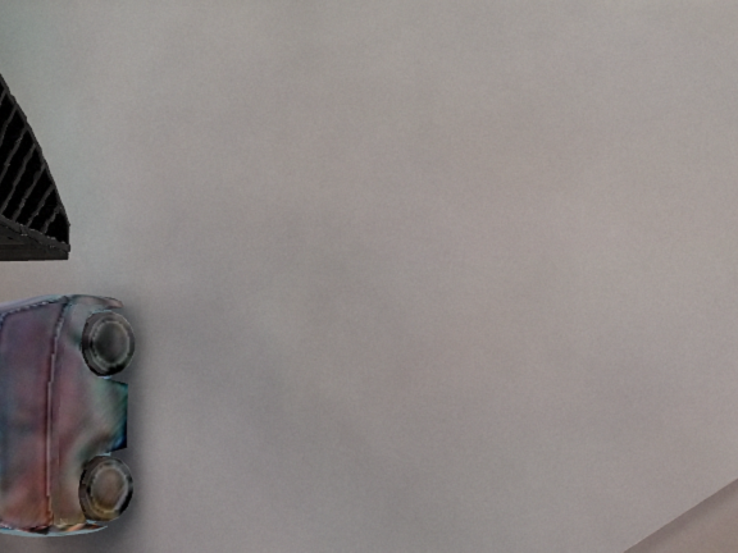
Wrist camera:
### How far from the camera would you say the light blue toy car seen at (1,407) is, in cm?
Roughly 19.4 cm.

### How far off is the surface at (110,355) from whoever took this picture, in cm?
Roughly 20.8 cm.

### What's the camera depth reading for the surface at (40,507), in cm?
Roughly 19.8 cm.

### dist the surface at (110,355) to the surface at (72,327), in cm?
Roughly 0.9 cm.

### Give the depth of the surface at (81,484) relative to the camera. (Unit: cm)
Roughly 20.2 cm.

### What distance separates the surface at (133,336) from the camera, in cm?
Roughly 21.3 cm.

